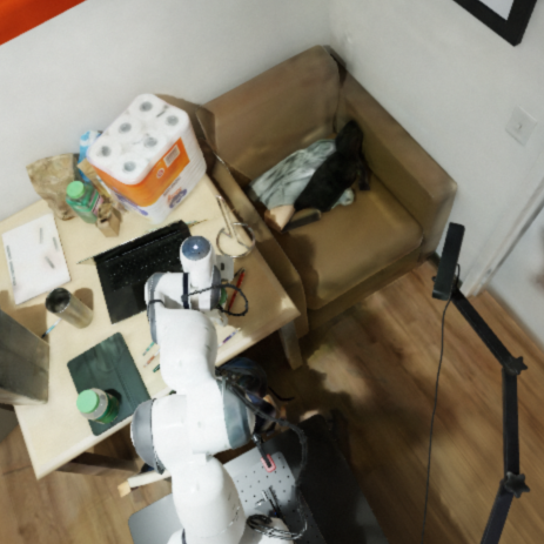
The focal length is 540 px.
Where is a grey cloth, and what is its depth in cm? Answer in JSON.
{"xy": [267, 188], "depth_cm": 219.2}
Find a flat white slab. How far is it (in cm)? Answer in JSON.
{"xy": [45, 266], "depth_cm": 188.3}
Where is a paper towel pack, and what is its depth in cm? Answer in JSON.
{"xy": [160, 143], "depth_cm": 171.8}
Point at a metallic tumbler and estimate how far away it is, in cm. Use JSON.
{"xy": [62, 304], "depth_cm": 170.4}
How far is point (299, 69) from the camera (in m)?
2.086
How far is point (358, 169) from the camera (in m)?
2.215
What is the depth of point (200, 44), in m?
1.887
